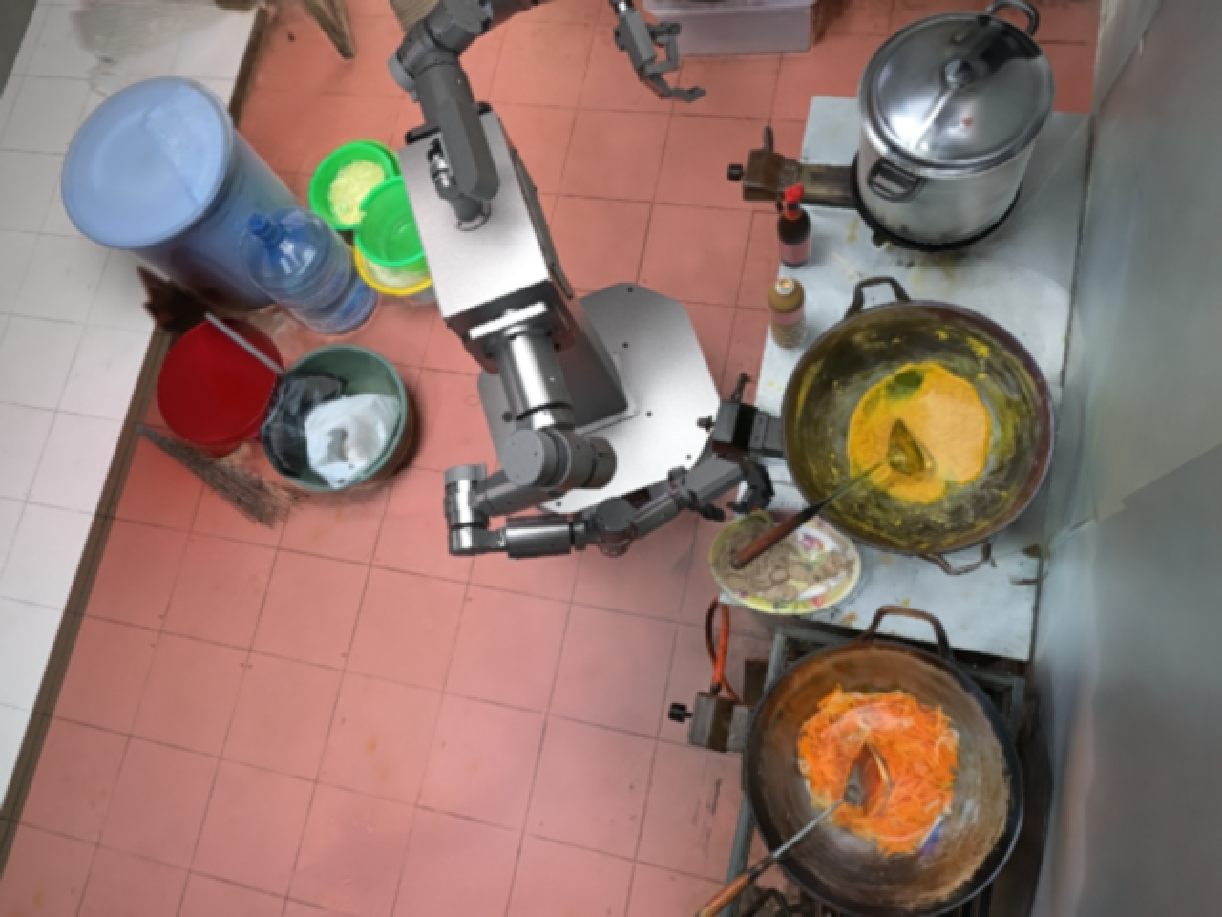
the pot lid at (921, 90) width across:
0.33 meters
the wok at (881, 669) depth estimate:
1.76 meters
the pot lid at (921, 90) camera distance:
1.77 meters
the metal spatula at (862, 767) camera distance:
1.74 meters
